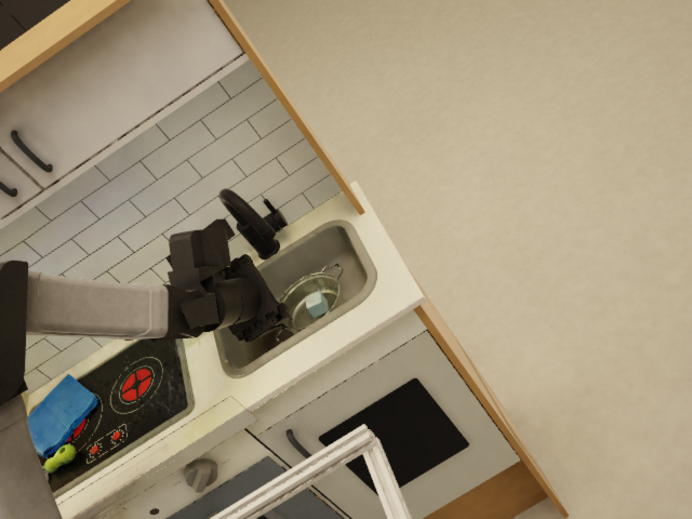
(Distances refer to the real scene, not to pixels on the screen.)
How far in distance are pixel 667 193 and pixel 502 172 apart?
443 mm

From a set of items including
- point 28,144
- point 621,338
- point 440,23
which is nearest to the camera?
point 28,144

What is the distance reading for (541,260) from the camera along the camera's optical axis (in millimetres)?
1761

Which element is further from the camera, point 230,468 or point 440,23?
point 440,23

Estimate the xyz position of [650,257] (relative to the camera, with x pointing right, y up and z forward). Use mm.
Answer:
(652, 3, 1621)

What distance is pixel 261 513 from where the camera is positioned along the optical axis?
0.859m

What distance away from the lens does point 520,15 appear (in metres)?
2.437

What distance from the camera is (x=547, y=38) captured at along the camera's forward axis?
2.290 m

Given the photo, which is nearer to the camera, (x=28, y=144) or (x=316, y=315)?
(x=28, y=144)

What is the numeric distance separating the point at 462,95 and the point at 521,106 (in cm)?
23.2

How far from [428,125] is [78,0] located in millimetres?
1551

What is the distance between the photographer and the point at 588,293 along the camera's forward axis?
163.9cm

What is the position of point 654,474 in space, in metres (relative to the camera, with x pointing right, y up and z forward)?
(0.545, -0.379, 1.334)

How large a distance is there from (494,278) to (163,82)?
110.0 cm

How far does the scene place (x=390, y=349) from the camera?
3.182 feet

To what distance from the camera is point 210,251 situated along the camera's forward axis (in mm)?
892

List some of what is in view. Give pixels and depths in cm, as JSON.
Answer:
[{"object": "oven knob", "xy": [201, 476], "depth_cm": 97.7}, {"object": "green handled spatula", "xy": [64, 451], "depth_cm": 102.1}, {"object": "blue cloth", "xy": [68, 397], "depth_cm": 111.5}]

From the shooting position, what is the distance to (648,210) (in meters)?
1.703
